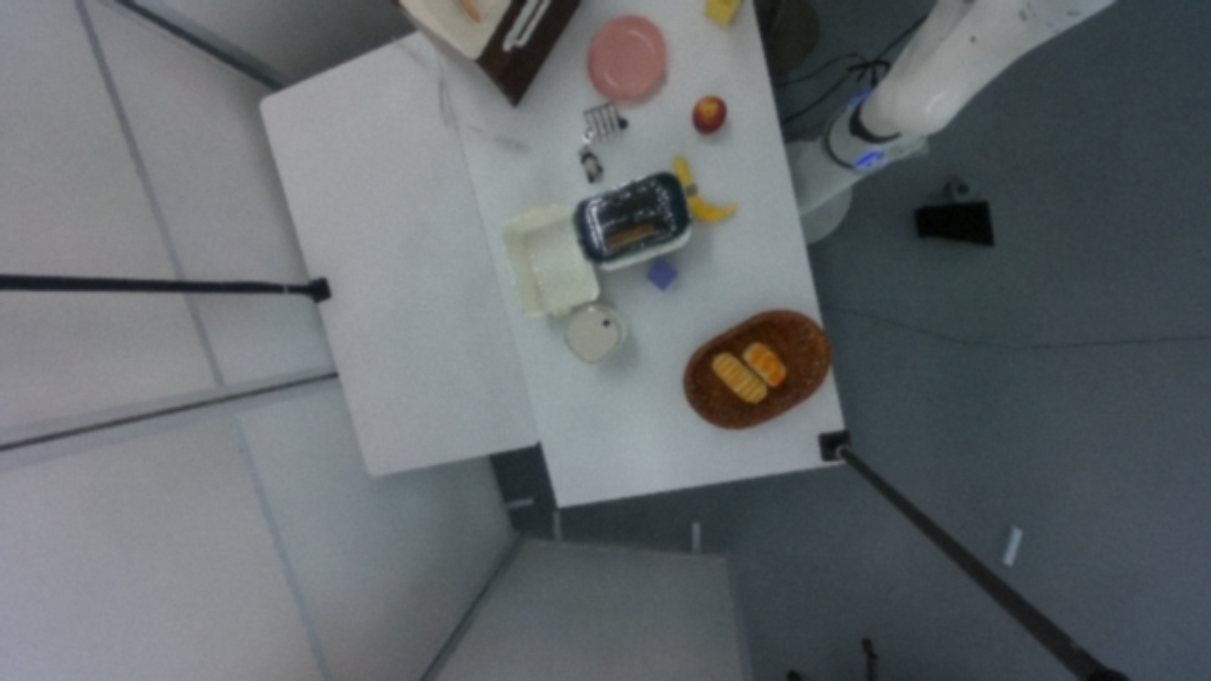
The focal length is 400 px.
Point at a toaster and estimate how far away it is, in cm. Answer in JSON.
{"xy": [604, 212], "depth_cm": 91.9}
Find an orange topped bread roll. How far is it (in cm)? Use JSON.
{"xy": [755, 360], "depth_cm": 96.7}
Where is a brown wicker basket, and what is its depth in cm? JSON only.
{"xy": [716, 392], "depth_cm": 103.9}
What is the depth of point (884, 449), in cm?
169.6
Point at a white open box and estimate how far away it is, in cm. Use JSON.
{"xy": [545, 256], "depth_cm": 108.2}
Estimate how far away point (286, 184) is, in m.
1.201
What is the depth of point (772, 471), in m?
1.042
